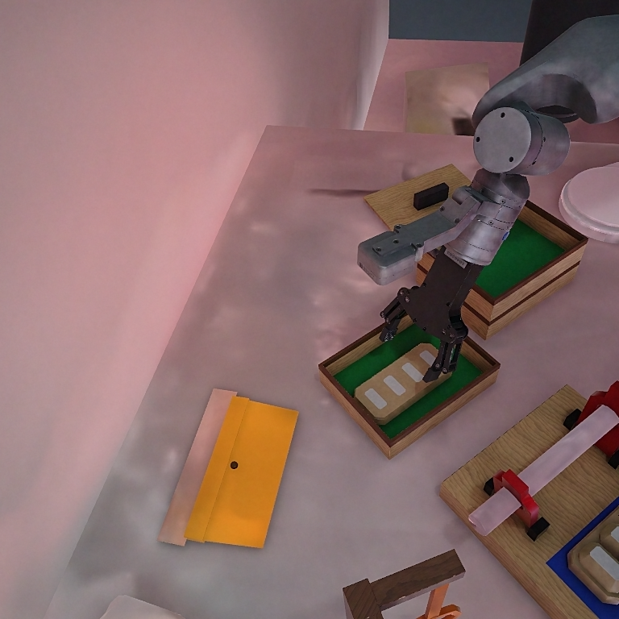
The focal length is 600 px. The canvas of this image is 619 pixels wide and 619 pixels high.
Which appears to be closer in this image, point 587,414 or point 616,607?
point 616,607

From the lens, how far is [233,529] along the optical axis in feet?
2.155

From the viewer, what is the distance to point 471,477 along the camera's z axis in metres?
0.642

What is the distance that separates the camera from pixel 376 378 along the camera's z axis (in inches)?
29.42

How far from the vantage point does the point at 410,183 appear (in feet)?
3.298

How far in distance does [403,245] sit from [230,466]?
332 millimetres

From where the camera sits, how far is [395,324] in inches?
28.39

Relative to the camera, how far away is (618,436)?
611mm

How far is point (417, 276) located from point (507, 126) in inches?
13.19

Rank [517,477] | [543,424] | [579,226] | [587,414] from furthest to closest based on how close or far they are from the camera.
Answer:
[579,226] > [543,424] > [587,414] > [517,477]

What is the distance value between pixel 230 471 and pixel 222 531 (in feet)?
0.227

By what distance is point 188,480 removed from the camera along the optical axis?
70.0cm

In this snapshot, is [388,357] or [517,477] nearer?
[517,477]

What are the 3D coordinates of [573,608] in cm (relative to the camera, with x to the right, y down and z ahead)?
(24.3, 27.4, 55.5)

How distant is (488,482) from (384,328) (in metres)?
0.208

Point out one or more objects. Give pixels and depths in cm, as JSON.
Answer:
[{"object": "flat yellow rectangle", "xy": [213, 511], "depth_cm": 67.2}, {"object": "rack", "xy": [404, 586], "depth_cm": 35.1}, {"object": "tray", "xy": [474, 317], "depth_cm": 78.7}, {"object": "pale rod", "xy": [591, 426], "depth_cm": 59.4}]

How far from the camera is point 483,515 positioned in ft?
1.794

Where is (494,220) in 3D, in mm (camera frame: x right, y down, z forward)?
(182, -87, 592)
